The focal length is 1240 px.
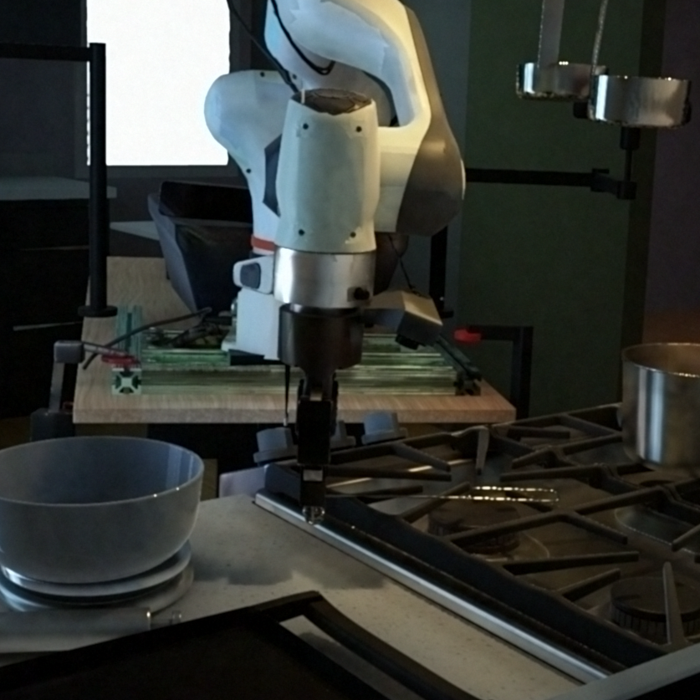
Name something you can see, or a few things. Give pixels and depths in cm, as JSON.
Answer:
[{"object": "metal ladle", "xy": [669, 94], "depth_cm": 78.9}, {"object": "bowl", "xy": [52, 530], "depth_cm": 88.6}]

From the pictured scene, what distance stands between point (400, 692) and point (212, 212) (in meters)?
1.199

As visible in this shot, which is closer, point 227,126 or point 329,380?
point 329,380

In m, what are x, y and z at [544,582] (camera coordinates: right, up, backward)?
(0.178, -0.212, -1.130)

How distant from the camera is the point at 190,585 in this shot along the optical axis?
40.36 inches

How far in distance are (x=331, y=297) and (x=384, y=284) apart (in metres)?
0.916

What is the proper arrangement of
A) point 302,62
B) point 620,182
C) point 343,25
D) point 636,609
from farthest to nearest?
1. point 620,182
2. point 302,62
3. point 343,25
4. point 636,609

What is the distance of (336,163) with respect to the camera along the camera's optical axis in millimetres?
1007

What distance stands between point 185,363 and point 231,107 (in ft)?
1.151

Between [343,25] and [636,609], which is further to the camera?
[343,25]

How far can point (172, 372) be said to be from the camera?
166.7cm

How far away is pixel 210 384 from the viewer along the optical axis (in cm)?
169.0

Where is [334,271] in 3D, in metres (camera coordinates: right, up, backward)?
(-0.013, 0.065, -1.028)

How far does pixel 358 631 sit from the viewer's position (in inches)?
35.16

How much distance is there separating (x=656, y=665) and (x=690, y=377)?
1.779ft

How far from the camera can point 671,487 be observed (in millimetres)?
1165

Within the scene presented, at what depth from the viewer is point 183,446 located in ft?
7.210

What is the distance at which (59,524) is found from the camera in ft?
2.902
